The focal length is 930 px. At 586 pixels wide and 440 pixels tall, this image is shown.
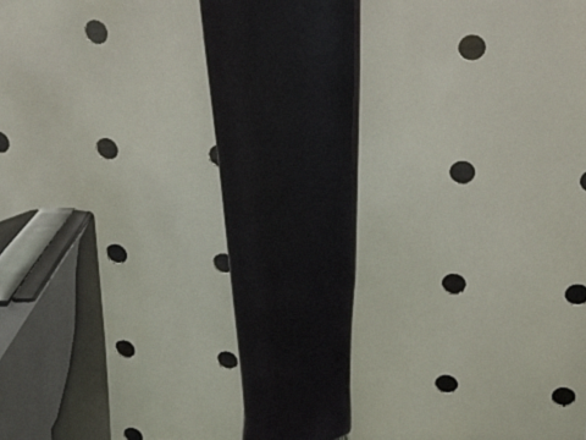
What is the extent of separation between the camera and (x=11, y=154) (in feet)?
0.771

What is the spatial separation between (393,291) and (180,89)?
2.82 inches

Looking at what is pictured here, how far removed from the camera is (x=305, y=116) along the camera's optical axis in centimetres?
12.2

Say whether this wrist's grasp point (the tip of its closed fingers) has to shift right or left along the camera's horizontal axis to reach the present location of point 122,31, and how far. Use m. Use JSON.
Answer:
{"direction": "left", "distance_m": 0.045}

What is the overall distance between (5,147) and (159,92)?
0.076 meters

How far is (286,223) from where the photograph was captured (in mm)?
129

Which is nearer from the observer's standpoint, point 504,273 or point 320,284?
point 320,284

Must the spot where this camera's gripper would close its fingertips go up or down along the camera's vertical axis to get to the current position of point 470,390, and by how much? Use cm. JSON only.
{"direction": "down", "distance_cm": 3.2}

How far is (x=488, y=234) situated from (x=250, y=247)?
0.102 m

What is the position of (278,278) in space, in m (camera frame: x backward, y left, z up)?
(-0.133, 0.002, -0.008)

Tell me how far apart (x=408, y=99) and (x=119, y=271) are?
89 millimetres

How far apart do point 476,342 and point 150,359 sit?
0.288 ft

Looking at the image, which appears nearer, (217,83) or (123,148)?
(217,83)

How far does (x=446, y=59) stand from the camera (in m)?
0.204

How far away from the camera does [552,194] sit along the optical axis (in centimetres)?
21.2

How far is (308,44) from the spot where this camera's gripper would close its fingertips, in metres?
0.045

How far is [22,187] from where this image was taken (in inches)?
9.38

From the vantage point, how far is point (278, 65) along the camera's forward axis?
0.391 ft

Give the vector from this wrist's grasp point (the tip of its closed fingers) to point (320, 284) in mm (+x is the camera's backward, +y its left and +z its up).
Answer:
(-45, 1, 3)

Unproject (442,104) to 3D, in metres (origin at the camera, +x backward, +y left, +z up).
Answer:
(-0.208, -0.034, 0.026)

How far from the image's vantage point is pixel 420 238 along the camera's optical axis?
22.2 cm

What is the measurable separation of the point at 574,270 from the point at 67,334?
0.549ft

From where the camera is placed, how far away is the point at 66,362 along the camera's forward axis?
7.3cm

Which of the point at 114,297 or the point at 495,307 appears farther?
the point at 114,297

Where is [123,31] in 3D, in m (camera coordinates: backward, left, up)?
(-0.216, 0.039, 0.044)

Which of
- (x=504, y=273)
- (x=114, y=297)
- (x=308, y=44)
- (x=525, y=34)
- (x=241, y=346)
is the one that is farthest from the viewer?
(x=114, y=297)

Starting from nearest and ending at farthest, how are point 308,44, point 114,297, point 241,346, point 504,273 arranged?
point 308,44, point 241,346, point 504,273, point 114,297
